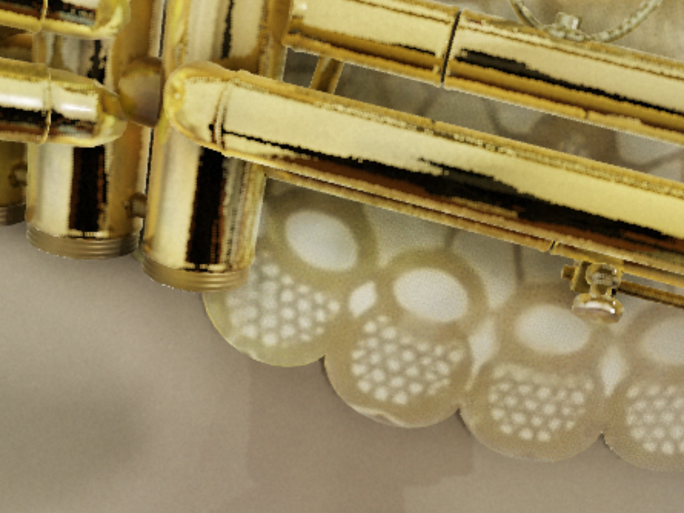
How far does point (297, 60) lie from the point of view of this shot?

Around 154 millimetres.

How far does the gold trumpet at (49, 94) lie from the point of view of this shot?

Around 111 millimetres.

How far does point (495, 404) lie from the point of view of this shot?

Around 156 millimetres.

